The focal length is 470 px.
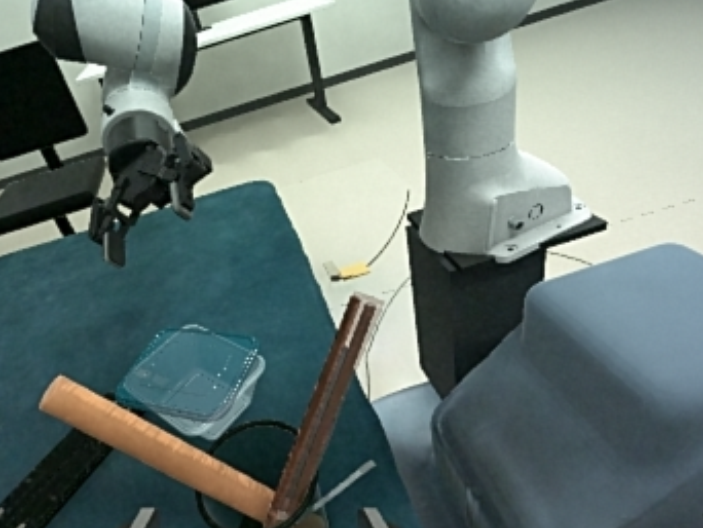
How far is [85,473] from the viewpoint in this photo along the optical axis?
0.462 meters

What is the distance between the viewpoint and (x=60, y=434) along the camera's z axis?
1.698 ft

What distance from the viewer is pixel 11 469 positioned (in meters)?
0.484

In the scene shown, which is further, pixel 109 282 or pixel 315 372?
pixel 109 282

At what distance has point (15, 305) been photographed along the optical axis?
0.760 meters

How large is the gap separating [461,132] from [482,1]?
0.562 feet

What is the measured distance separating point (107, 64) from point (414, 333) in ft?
4.007

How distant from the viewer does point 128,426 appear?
0.299 meters

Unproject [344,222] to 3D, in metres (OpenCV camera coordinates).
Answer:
(-0.058, -0.184, 2.143)

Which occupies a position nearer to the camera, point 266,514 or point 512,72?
point 266,514

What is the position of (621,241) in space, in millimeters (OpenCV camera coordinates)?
(857, -78, 1782)

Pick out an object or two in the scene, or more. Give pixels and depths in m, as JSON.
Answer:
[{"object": "wooden rolling pin", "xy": [149, 450], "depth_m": 0.307}, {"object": "brown chopsticks", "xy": [303, 463], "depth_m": 0.337}, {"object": "office chair", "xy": [72, 183], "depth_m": 1.734}, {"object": "teal lid", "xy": [208, 358], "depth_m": 0.504}]

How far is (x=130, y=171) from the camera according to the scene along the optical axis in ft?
1.564

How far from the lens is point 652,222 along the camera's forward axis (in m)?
1.843

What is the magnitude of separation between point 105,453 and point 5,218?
5.114ft

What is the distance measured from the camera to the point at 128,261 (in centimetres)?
82.6

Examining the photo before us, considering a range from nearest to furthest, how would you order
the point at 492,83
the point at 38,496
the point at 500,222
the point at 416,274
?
the point at 38,496
the point at 492,83
the point at 500,222
the point at 416,274

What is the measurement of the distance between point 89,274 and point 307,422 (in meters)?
0.675
